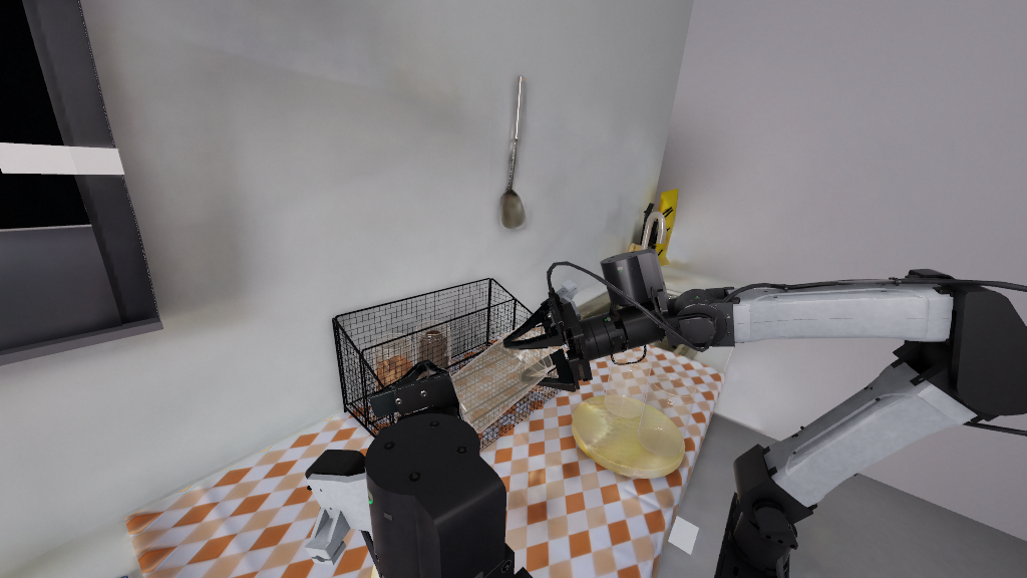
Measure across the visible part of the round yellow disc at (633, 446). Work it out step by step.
Actual size ~ 21.1 cm
Edge pixels: (586, 399), (662, 475)
Size in the image = sqrt((662 - 586)**2 + (475 - 399)**2) = 107 px
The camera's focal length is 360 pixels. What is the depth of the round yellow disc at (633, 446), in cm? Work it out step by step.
Distance from the camera = focal length * actual size / size in the image = 360 * 21.1 / 107 = 71.0 cm
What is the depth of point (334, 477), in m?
0.269
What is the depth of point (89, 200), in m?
0.354
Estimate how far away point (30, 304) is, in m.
0.356
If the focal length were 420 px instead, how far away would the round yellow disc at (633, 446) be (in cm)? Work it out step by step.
Distance from the camera = focal length * actual size / size in the image = 420 * 21.1 / 107 = 82.8 cm
